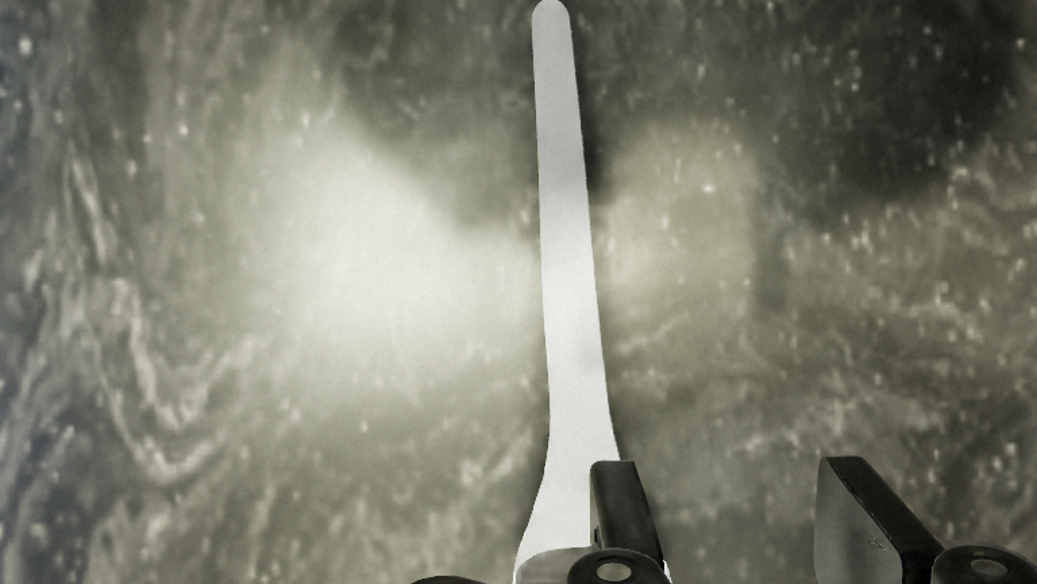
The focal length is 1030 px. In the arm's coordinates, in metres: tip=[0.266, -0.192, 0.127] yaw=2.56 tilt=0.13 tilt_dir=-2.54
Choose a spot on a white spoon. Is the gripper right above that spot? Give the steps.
White spoon: at (567, 513)
Where the gripper would land: (661, 434)
Error right in the picture ≈ -0.020 m
Error up in the picture ≈ -0.015 m
Picture right, in the arm's axes = (cos(yaw), sin(yaw)) = (cos(2.56), sin(2.56)) = (-0.836, 0.549)
Picture up, in the arm's axes = (-sin(yaw), cos(yaw)) = (-0.549, -0.836)
Move = error right × picture right + error up × picture up = -0.020 × (-0.836, 0.549) + (-0.015) × (-0.549, -0.836) = (0.025, 0.002) m
Goal = tip + move = (0.266, -0.192) + (0.025, 0.002) = (0.291, -0.190) m
Length of the move = √(0.025² + 0.002²) = 0.025 m
Lined up (within 0.02 m)? 0.025 ≥ 0.02, so no
